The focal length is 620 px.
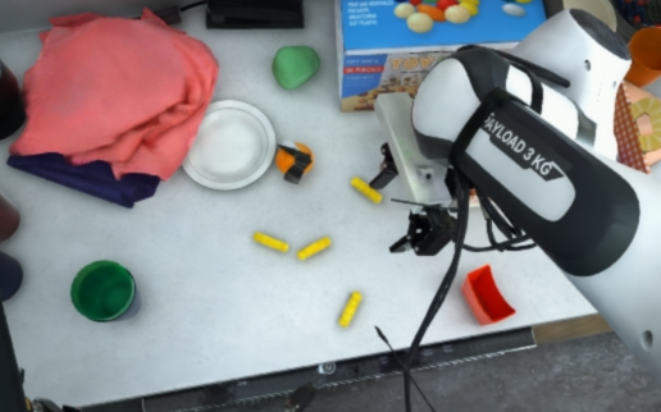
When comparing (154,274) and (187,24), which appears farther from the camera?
(187,24)

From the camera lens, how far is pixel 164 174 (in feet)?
3.013

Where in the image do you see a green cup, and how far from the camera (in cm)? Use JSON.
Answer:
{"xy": [96, 287], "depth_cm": 85.3}

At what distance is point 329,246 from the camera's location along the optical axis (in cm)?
92.4

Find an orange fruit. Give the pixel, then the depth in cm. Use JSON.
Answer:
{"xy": [297, 160], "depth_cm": 92.3}

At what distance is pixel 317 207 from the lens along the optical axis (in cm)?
94.5

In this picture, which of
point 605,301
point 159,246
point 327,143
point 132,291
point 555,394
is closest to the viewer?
point 605,301

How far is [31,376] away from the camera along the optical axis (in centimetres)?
85.6

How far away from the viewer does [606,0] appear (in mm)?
1031

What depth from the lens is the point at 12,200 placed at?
0.944 m

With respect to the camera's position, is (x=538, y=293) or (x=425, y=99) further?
(x=538, y=293)

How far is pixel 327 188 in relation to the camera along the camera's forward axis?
955 millimetres

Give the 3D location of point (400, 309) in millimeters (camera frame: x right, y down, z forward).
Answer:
(102, 150, 893)

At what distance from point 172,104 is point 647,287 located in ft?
2.496

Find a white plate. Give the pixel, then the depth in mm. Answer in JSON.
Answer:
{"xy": [224, 143], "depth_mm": 977}

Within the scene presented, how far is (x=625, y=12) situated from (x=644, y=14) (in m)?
0.031

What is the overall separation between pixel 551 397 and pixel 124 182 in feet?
4.318

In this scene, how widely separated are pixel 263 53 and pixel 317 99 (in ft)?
0.410

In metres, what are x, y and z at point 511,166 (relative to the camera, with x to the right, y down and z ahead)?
(0.117, -0.025, 0.398)

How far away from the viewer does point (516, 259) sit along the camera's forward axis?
3.020ft
